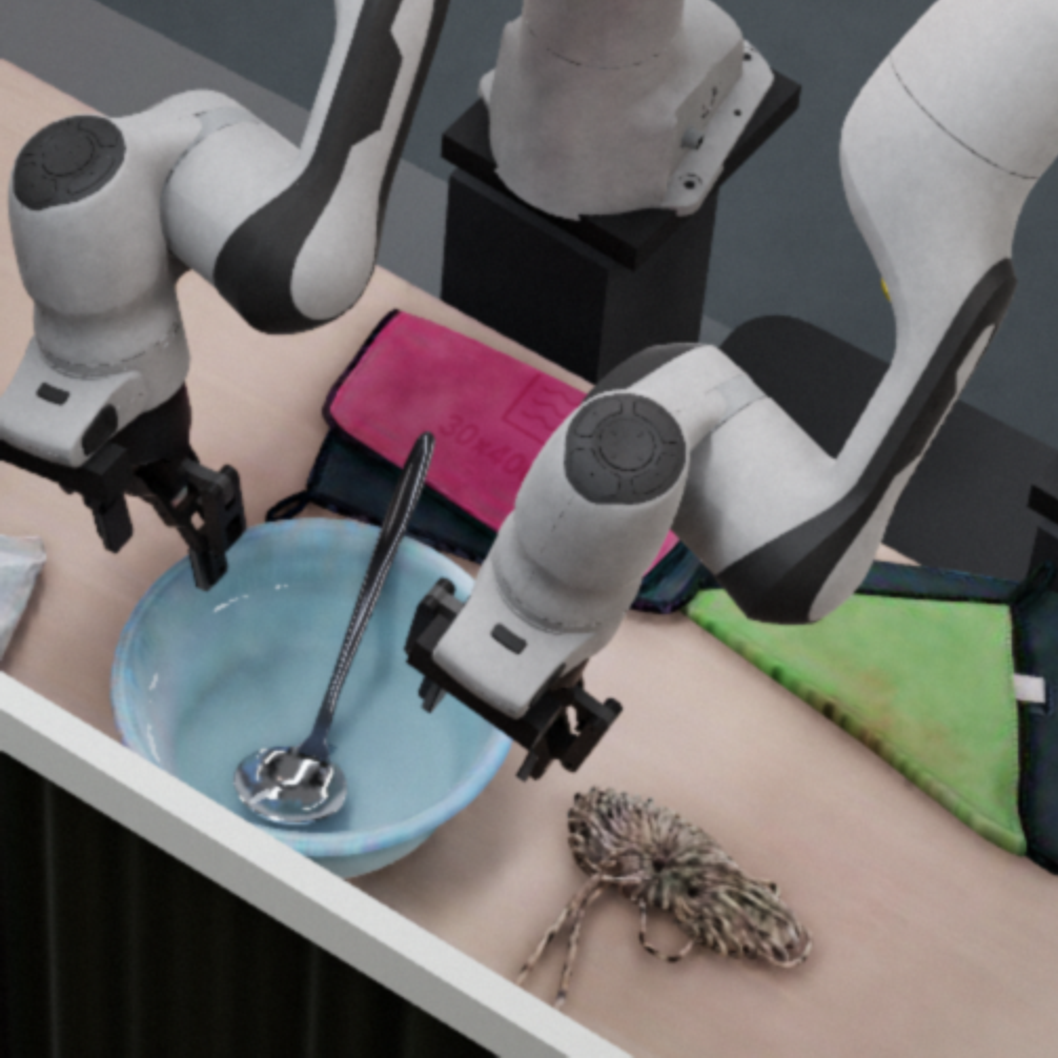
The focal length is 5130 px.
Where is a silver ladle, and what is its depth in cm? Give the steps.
Pixel: (409, 499)
Edges: (348, 653), (429, 431)
Apparent span = √((429 − 348)² + (653 − 431)²) = 236 px
Actual span ≈ 15.2 cm
Depth = focal length × actual span / apparent span = 5130 × 15.2 / 236 = 330.4 cm
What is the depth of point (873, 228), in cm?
288.9
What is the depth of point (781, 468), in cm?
294.6
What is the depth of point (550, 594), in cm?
295.3
